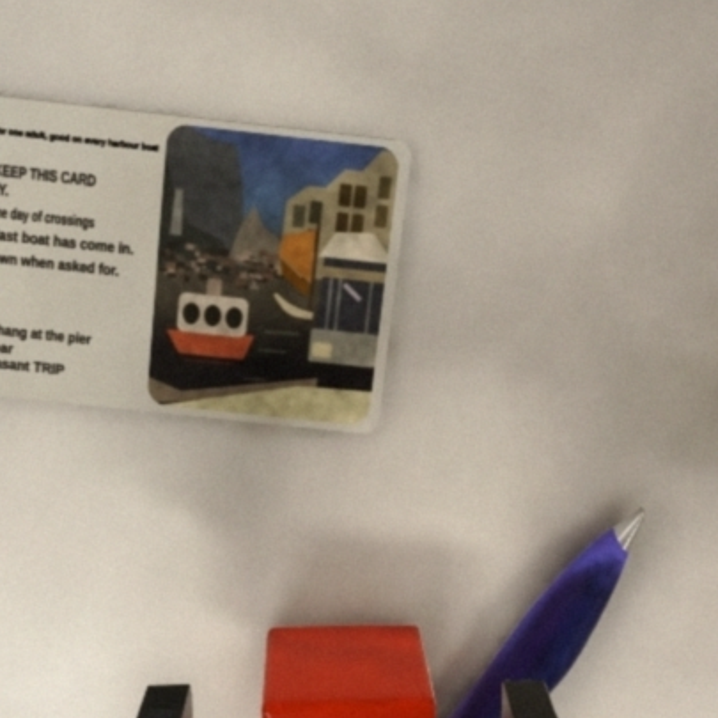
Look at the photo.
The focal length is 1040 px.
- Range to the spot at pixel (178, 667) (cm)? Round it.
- 20 cm.
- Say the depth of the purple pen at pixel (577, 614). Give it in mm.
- 194 mm.
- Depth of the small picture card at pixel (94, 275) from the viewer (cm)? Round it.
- 19 cm.
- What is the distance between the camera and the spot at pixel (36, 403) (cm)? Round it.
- 19 cm.
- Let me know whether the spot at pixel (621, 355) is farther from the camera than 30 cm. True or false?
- False.
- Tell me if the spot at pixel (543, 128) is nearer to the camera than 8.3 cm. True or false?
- False.
